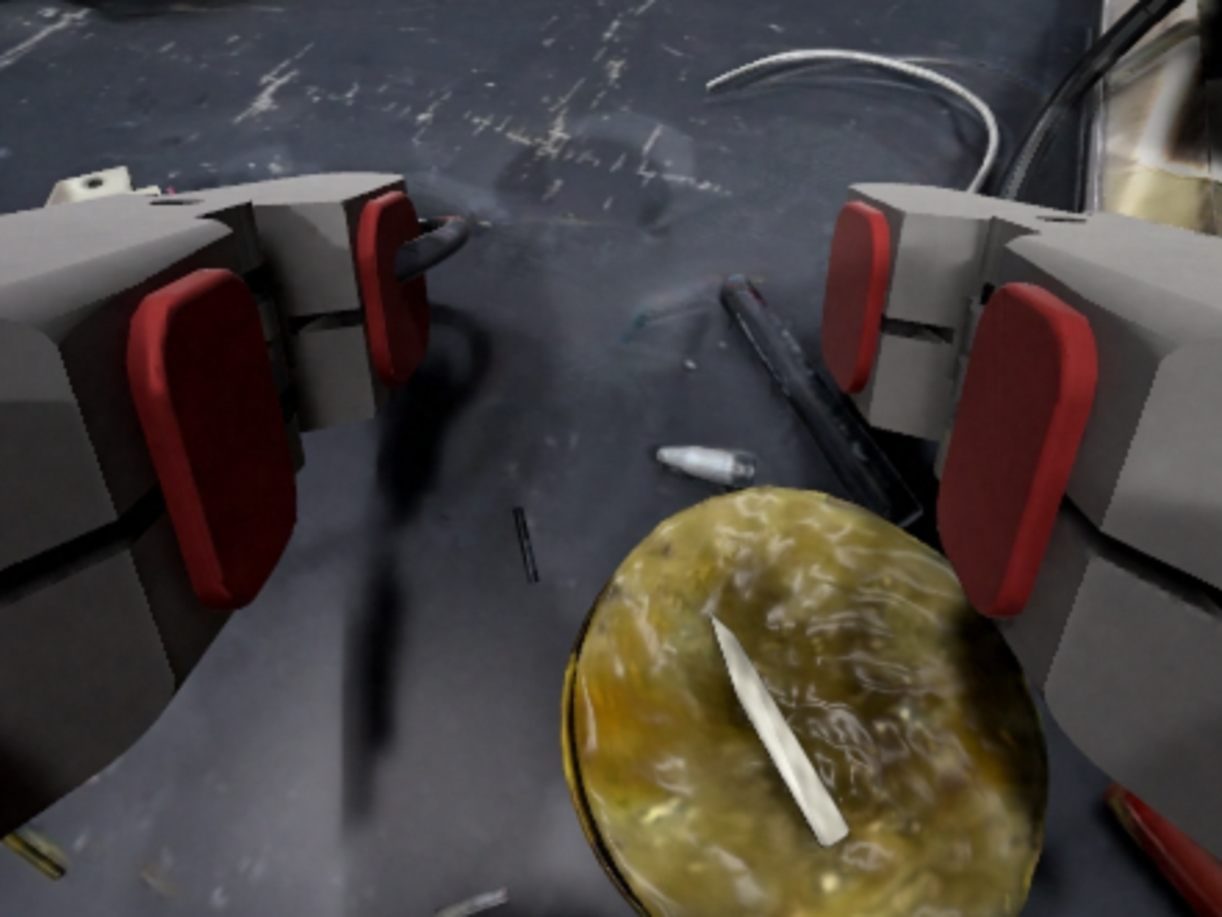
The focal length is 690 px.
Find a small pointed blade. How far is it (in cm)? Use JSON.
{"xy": [824, 818], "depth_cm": 9.4}
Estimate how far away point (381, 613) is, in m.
0.134
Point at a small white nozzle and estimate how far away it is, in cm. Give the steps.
Location: (735, 466)
Edge pixels: (657, 454), (753, 473)
Size in the image = √((753 - 657)² + (473 - 454)²) = 98 px
Actual size ≈ 2.1 cm
Depth = focal length × actual size / size in the image = 690 × 2.1 / 98 = 14.8 cm
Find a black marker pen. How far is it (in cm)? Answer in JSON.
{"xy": [885, 500], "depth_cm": 14.0}
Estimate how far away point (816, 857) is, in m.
0.098
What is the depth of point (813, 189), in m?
0.208
